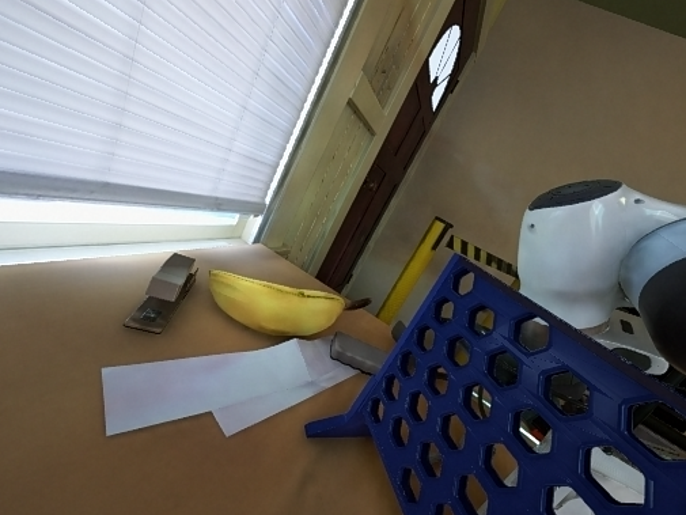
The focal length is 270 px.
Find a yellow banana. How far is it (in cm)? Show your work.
Location: (242, 299)
Edges: (281, 335), (290, 288)
Size in the image = √((290 - 281)² + (335 - 288)²) = 48 px
Physical size ≈ 7.3 cm
Distance = focal length · physical size / size in the image = 270 · 7.3 / 48 = 41.1 cm
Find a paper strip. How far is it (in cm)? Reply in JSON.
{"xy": [251, 413], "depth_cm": 28.4}
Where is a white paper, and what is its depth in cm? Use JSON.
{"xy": [144, 387], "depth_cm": 25.5}
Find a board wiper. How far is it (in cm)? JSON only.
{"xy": [372, 360], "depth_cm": 44.4}
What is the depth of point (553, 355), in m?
0.17
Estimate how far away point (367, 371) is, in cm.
43.8
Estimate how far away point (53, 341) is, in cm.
25.4
